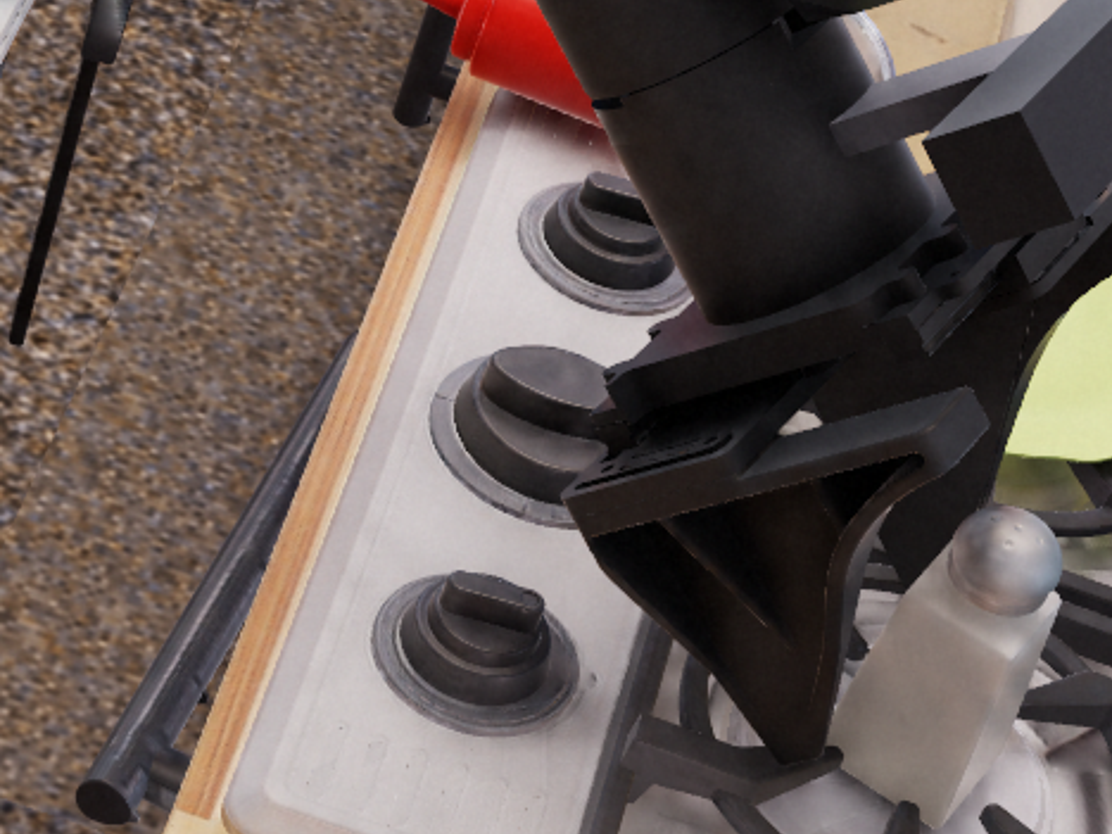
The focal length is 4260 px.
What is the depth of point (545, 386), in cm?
102.9
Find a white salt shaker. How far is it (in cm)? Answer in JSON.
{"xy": [994, 616], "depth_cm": 95.2}
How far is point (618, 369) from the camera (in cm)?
92.7
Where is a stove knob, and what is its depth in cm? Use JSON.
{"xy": [485, 614], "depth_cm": 97.3}
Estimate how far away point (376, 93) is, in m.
1.996
